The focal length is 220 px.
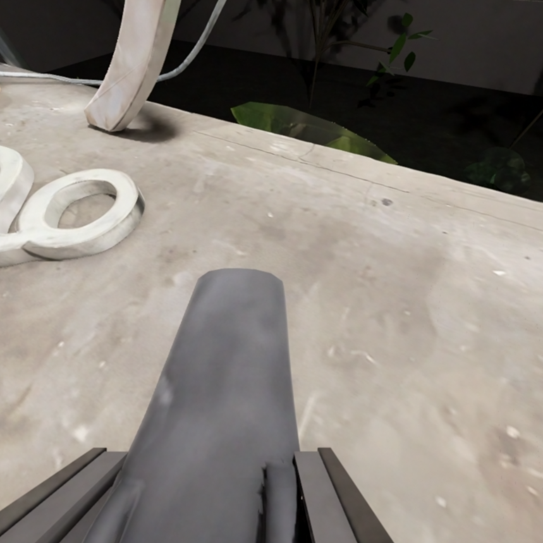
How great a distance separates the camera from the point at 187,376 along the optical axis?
7.1 cm

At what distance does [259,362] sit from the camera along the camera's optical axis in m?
0.077

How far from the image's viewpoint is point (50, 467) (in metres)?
0.086

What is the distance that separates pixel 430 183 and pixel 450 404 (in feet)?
0.686

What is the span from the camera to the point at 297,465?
56 mm

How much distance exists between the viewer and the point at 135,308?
0.450ft

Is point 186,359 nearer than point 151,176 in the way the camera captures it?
Yes

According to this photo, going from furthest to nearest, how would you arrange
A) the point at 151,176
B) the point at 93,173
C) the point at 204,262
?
the point at 151,176
the point at 93,173
the point at 204,262

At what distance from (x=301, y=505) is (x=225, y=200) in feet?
0.681

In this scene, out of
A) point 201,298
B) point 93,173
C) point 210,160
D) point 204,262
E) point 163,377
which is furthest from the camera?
point 210,160

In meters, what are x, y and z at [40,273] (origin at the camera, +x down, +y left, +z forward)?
(0.003, 0.167, 0.150)

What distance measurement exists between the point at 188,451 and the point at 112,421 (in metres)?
0.076

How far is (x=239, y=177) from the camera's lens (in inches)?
9.11

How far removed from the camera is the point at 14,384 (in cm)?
10.6

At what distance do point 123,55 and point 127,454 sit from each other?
0.312 metres

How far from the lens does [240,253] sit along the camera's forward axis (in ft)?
0.557

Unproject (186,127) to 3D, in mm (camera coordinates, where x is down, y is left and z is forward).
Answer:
(-180, 111, 296)

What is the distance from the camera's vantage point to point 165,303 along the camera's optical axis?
140 mm

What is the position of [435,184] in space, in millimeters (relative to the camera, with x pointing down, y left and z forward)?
(-83, -161, 236)

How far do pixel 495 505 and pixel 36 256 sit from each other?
11.71 inches

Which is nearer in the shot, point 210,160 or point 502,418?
point 502,418

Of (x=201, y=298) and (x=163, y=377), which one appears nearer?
(x=163, y=377)

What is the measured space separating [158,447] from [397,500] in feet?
0.341
